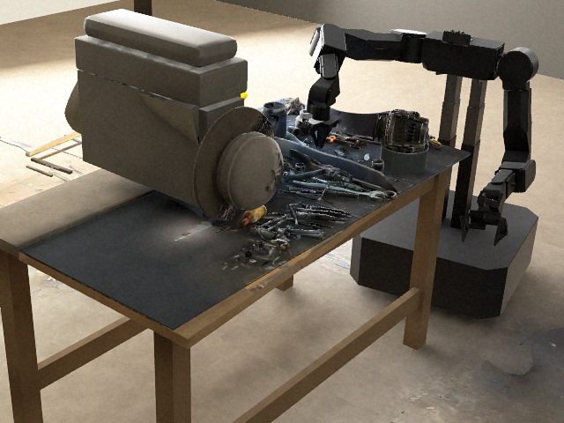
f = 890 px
the alternator located at (413, 131) camera depth (feet) = 8.7
the orange handled pliers located at (329, 139) camera depth (feet) = 9.6
the large spanner located at (370, 197) camera depth (feet) = 8.3
the spot at (413, 320) camera depth (feet) = 10.2
the spot at (477, 89) camera depth (feet) = 10.6
the spot at (291, 167) camera depth (feet) = 8.9
distance camera to the spot at (130, 162) (feet) = 8.0
